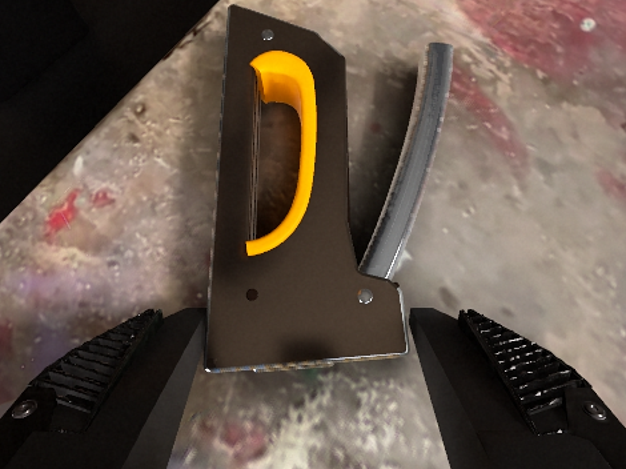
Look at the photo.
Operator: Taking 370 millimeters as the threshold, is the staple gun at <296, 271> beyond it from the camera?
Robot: no
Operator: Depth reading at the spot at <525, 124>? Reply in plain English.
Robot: About 199 millimeters from the camera.
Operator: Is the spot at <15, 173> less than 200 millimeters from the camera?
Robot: no
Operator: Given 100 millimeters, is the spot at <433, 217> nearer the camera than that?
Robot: no
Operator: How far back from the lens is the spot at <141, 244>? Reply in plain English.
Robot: The spot at <141, 244> sits about 180 millimeters away.
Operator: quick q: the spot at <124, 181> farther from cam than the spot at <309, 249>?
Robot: yes
